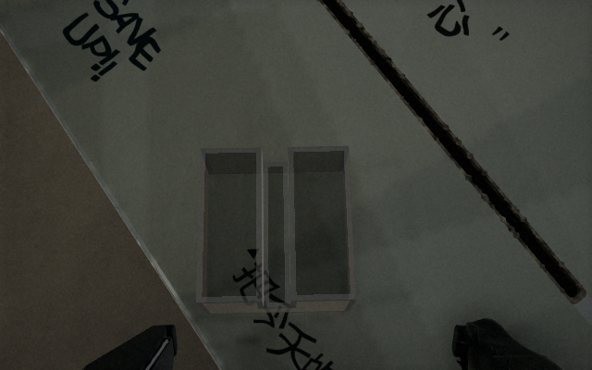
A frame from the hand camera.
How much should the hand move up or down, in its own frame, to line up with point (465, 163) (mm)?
48 mm down
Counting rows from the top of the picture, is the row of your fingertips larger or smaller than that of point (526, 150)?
larger
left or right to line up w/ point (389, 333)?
right
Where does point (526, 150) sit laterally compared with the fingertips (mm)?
45 mm right
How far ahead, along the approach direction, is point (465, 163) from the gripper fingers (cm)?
roughly 15.7 cm
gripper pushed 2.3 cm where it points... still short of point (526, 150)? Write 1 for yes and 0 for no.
1
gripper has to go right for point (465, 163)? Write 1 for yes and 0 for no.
1
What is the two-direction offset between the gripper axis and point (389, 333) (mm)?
15 mm right, then 12 mm down
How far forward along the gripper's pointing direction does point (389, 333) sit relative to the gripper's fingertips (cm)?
roughly 1.4 cm
